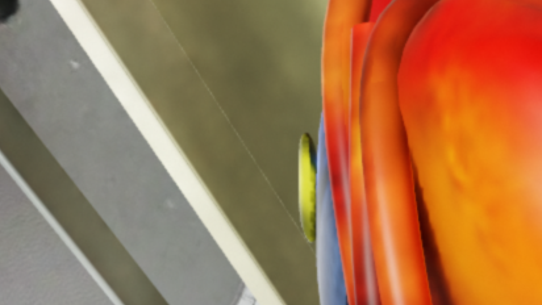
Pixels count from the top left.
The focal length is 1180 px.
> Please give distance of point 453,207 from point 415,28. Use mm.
Straight line: 23mm.
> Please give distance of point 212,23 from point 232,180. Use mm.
Straight line: 49mm.
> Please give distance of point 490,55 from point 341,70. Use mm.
Straight line: 31mm.
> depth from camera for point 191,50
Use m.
That's 0.341m.
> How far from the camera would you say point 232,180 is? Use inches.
Roughly 13.4in.
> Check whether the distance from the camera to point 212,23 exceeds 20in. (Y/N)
N
